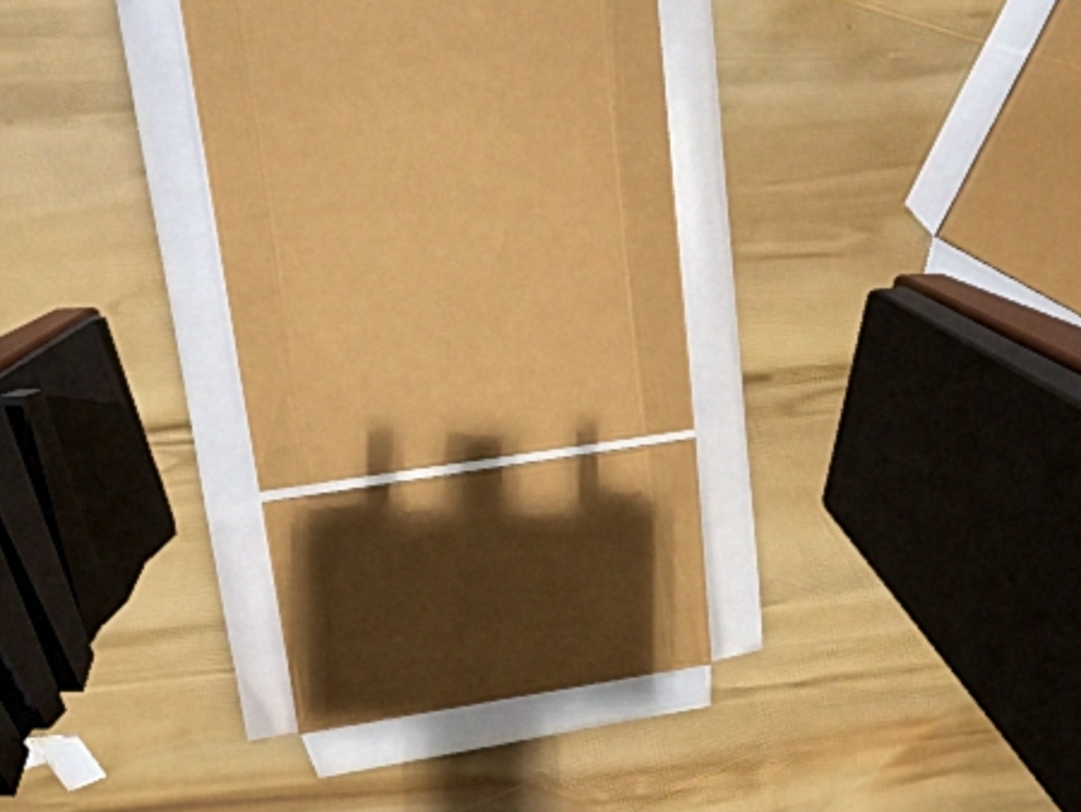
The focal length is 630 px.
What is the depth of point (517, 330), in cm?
27.0
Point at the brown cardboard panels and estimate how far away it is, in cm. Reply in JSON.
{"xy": [541, 121], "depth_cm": 26.2}
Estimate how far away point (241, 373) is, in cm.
26.2
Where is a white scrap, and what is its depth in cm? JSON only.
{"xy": [68, 765], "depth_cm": 27.5}
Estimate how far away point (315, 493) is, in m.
0.27
